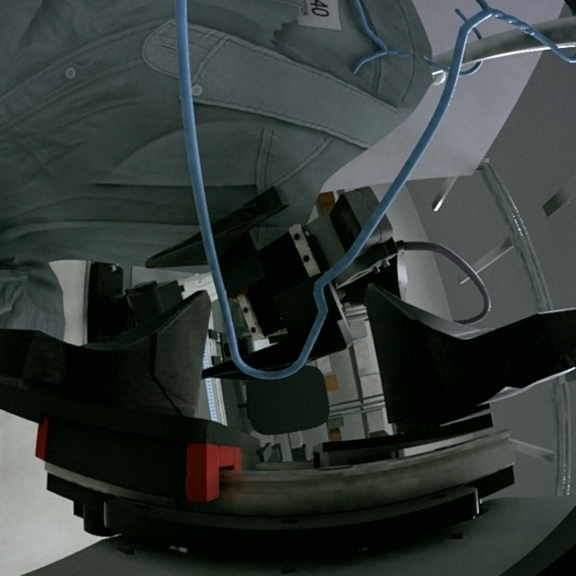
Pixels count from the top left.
Input: Using depth, how far is the empty blue hanger at column 222, row 293 from the point at column 274, row 271? [millimetres]
Output: Approximately 125 mm.
Input: What's the 3D distance the point at column 84, row 392 to the point at column 291, row 15? [millimetres]
Output: Approximately 220 mm.
Input: Which has the larger distance to the camera, the point at column 274, row 271 or the point at column 84, row 392?
Output: The point at column 274, row 271.
Input: At what distance from the camera does the empty blue hanger at column 222, row 293 appear? [millimetres]
Output: Approximately 128 mm.
